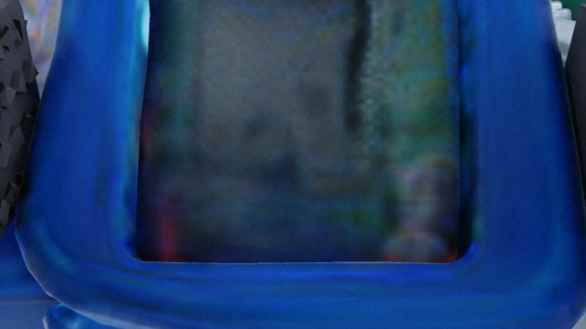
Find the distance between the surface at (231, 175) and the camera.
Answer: around 0.088 meters
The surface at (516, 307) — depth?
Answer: around 0.075 meters
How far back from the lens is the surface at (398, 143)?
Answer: around 0.089 meters
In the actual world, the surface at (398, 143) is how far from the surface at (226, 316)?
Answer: around 0.033 meters
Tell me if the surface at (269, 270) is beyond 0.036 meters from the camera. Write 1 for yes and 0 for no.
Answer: 1
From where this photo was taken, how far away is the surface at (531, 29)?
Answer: around 0.087 meters
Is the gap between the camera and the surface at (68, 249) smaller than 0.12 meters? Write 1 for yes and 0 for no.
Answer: 1
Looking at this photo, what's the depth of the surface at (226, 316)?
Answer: around 0.076 meters
